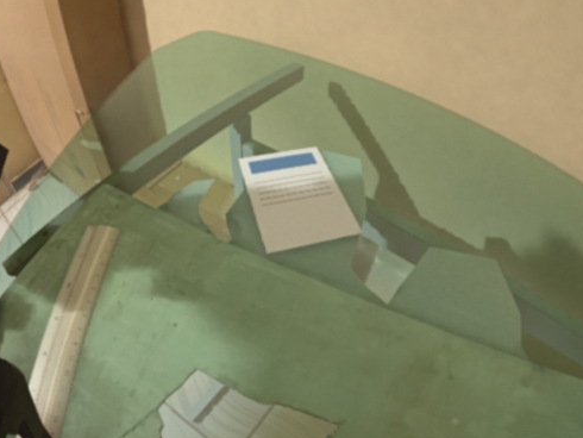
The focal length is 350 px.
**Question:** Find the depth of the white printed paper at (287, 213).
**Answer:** I'd estimate 0.255 m.

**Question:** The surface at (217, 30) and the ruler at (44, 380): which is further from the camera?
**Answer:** The surface at (217, 30), it's more distant.

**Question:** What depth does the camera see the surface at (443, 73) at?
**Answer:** Around 0.371 m.

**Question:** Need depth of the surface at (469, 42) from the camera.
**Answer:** The camera is 0.326 m from the surface at (469, 42).

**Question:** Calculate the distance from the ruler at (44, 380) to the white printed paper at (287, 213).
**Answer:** Looks like 0.201 m.

